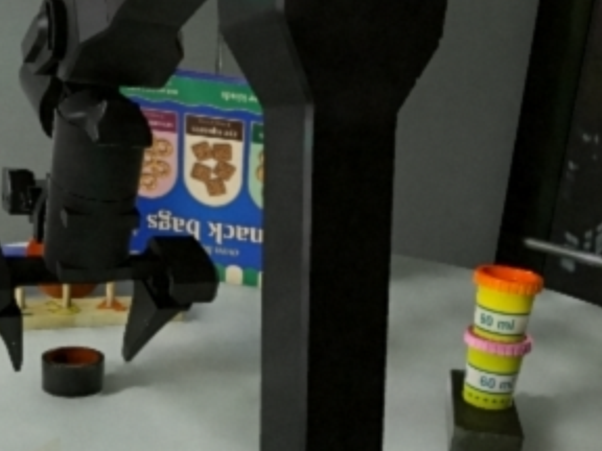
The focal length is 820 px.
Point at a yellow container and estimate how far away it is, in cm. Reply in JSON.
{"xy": [504, 322], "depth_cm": 59.2}
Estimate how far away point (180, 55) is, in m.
0.477
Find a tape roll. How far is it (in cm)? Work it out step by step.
Pixel: (59, 366)
Edge pixels: (41, 372), (103, 372)
Apparent size = 103 - 41 = 62 px
Real size ≈ 4.4 cm
Distance = focal length × real size / apparent size = 820 × 4.4 / 62 = 58.2 cm
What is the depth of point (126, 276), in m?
0.569
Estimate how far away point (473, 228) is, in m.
2.169
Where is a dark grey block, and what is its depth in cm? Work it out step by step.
Pixel: (473, 433)
Edge pixels: (445, 421), (520, 421)
Apparent size = 520 - 445 = 75 px
Real size ≈ 5.5 cm
Distance = focal length × real size / apparent size = 820 × 5.5 / 75 = 60.1 cm
